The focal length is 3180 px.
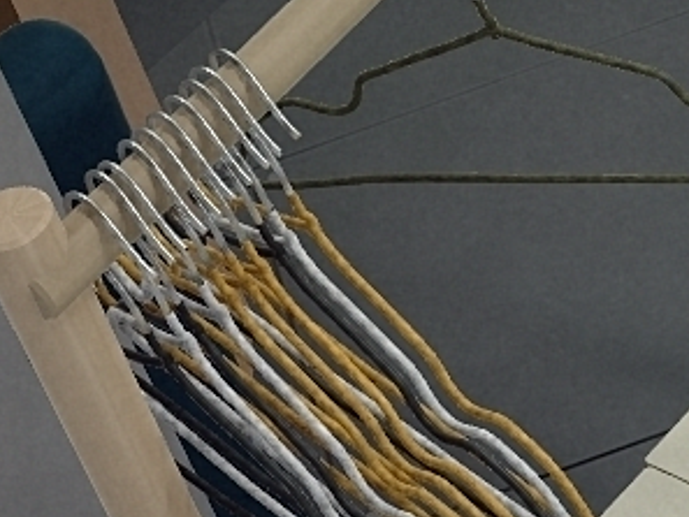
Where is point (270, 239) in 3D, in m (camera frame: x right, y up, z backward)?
(-0.029, 0.007, -1.255)

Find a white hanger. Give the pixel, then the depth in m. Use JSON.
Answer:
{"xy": [395, 351], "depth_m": 1.236}

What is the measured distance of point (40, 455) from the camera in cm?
182.0

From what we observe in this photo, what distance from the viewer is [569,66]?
2930mm

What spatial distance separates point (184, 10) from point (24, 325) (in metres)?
2.004

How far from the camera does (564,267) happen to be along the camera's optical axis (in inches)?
107.69

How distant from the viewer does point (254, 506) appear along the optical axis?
231.3 centimetres

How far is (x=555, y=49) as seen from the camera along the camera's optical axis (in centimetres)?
131.8

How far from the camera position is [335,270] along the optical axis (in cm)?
282.0

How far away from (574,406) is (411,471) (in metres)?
1.406

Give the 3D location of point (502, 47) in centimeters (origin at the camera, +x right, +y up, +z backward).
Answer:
(14.7, 19.7, -297.8)

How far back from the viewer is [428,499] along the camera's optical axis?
1200 millimetres

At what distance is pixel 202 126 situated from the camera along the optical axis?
119.7 cm
